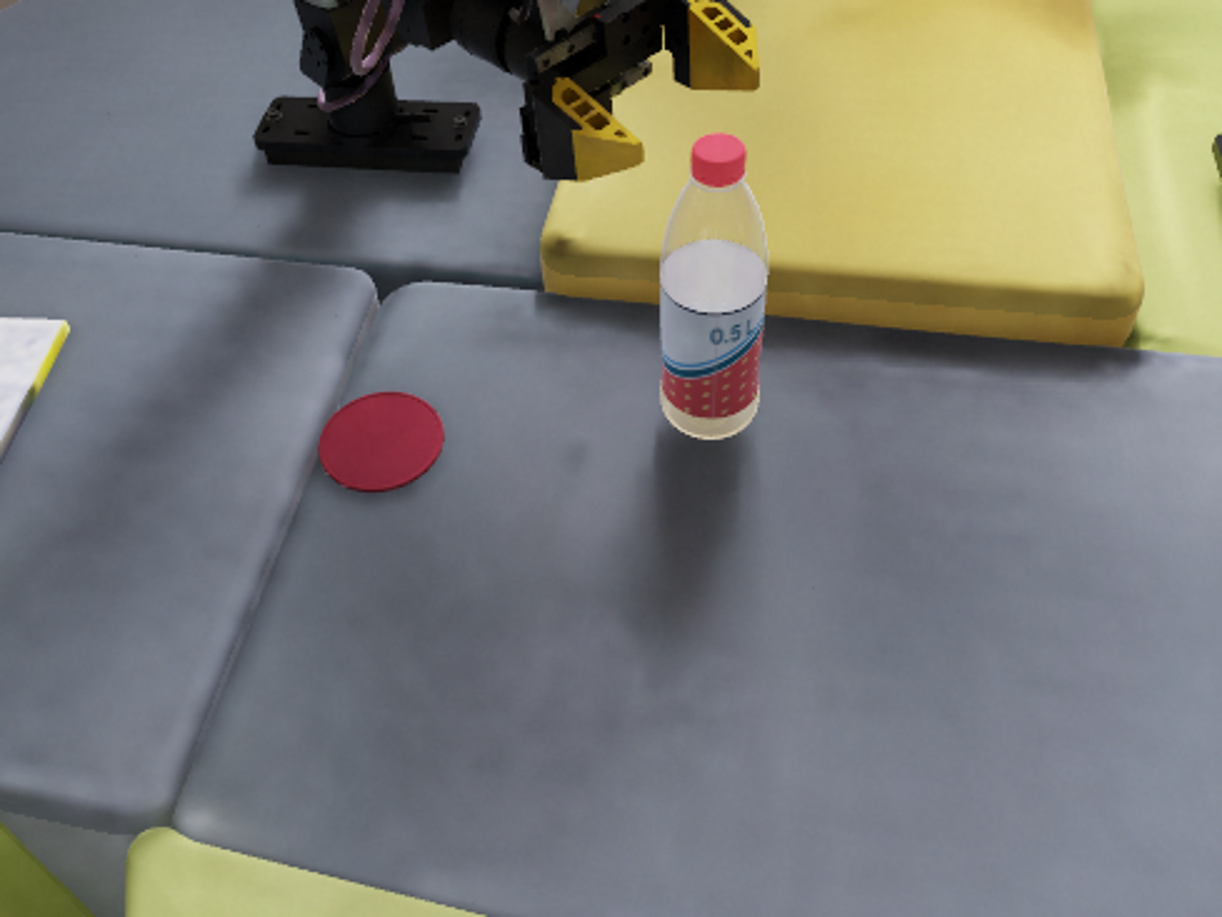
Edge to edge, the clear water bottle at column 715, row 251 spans 6.5 centimetres.
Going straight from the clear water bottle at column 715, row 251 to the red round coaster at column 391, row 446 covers 28.0 centimetres.
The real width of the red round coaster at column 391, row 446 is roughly 9.0 centimetres.
